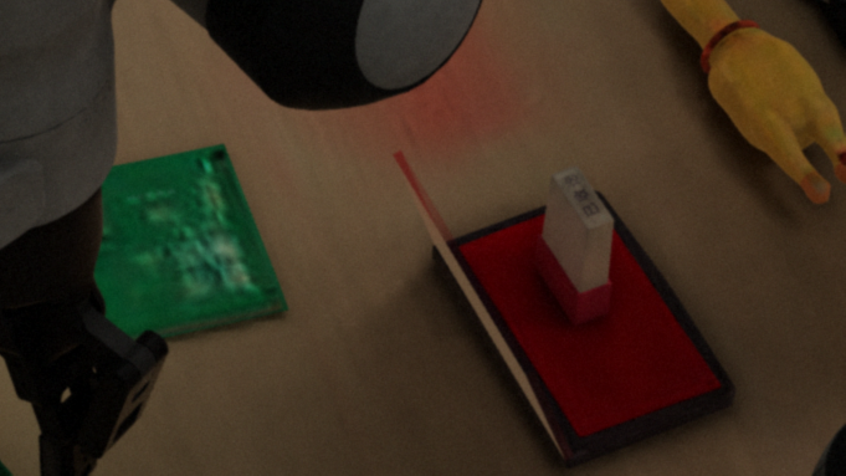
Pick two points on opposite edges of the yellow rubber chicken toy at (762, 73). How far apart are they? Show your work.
Real size ≈ 4.3 cm
Opposite edges: (720, 105), (794, 49)
Size in the image = √((794 − 720)² + (105 − 49)²) = 93 px
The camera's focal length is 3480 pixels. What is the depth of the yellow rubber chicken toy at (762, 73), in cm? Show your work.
Distance = focal length × real size ÷ size in the image = 3480 × 4.3 ÷ 93 = 160.9 cm
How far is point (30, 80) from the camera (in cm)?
116.6
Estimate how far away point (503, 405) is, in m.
1.50
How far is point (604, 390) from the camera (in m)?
1.49
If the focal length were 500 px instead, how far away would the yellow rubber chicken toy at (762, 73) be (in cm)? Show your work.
Distance = focal length × real size ÷ size in the image = 500 × 4.3 ÷ 93 = 23.1 cm
